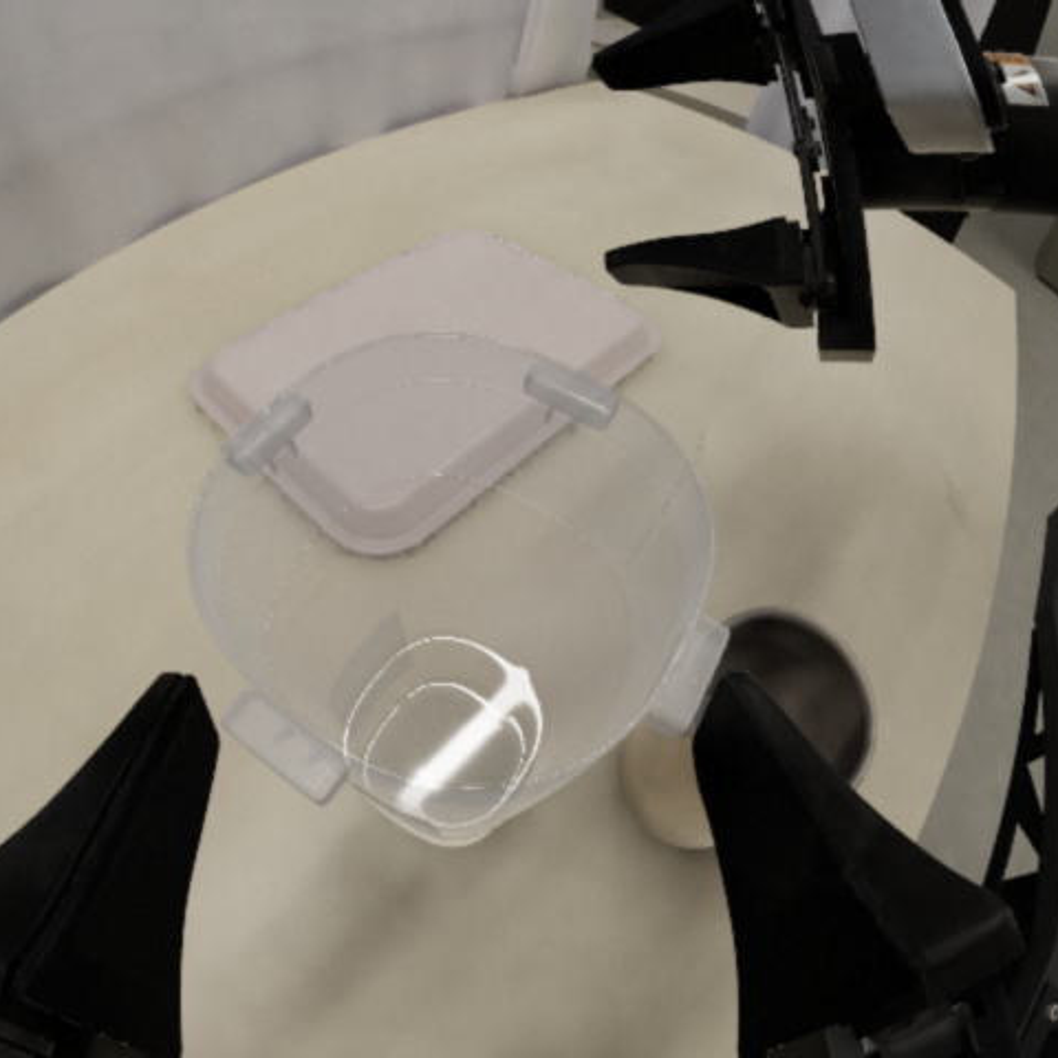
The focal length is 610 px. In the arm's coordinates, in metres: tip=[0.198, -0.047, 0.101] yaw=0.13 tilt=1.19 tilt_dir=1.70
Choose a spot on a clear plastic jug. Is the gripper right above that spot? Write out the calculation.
Clear plastic jug: pixel (400, 620)
Where the gripper would land: (447, 793)
Gap right in the picture ≈ -0.016 m
Gap up in the picture ≈ 0.054 m
Picture right, in the arm's axes = (cos(yaw), sin(yaw)) = (cos(0.13), sin(0.13)) = (0.992, 0.130)
Picture up, in the arm's axes = (-sin(yaw), cos(yaw)) = (-0.130, 0.992)
Move = gap right × picture right + gap up × picture up = -0.016 × (0.992, 0.130) + 0.054 × (-0.130, 0.992) = (-0.023, 0.051) m
Target = tip + move = (0.198, -0.047) + (-0.023, 0.051) = (0.175, 0.004) m
Distance to move = √((-0.023)² + 0.051²) = 0.056 m
Lined up (within 0.02 m)? 0.056 ≥ 0.02, so no
